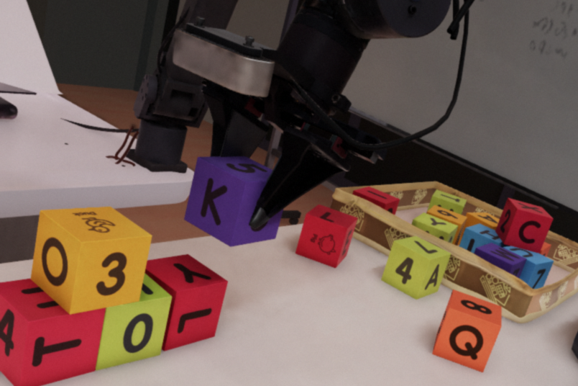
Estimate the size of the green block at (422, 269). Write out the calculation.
Actual span ≈ 6.9 cm
Endpoints: (388, 257), (442, 277)
Span in pixels = √((442 − 388)² + (277 − 257)²) = 58 px
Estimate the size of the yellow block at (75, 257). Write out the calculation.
Actual span ≈ 7.0 cm
Endpoints: (34, 252), (145, 268)
Span in pixels = √((145 − 34)² + (268 − 252)²) = 112 px
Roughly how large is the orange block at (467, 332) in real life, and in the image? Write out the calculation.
Actual span ≈ 6.8 cm
Endpoints: (457, 362), (480, 298)
Span in pixels = √((480 − 457)² + (362 − 298)²) = 68 px
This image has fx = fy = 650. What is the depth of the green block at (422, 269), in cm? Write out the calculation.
Distance = focal length × actual span ÷ span in pixels = 650 × 6.9 ÷ 58 = 77.3 cm
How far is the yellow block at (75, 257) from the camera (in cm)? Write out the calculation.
Distance = focal length × actual span ÷ span in pixels = 650 × 7.0 ÷ 112 = 40.6 cm
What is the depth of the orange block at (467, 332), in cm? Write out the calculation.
Distance = focal length × actual span ÷ span in pixels = 650 × 6.8 ÷ 68 = 65.0 cm
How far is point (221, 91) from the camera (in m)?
0.486
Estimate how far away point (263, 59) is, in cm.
39.9
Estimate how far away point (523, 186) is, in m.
1.955
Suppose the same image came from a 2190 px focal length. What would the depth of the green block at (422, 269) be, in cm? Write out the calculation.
Distance = focal length × actual span ÷ span in pixels = 2190 × 6.9 ÷ 58 = 260.5 cm
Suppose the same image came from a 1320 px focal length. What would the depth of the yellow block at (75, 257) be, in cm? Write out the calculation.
Distance = focal length × actual span ÷ span in pixels = 1320 × 7.0 ÷ 112 = 82.5 cm
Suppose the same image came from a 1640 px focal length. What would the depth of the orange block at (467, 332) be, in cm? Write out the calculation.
Distance = focal length × actual span ÷ span in pixels = 1640 × 6.8 ÷ 68 = 164.0 cm
